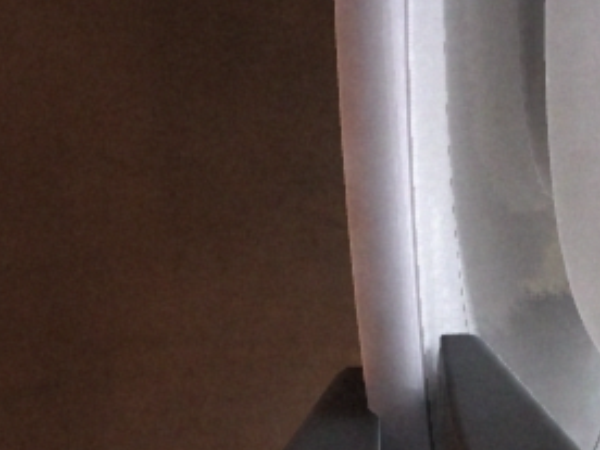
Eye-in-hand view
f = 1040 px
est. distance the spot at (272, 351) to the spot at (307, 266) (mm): 15
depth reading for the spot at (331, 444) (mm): 60
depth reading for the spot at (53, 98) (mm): 101
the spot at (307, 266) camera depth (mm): 163
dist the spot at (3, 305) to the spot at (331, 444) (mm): 50
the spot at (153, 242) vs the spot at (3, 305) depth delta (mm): 21
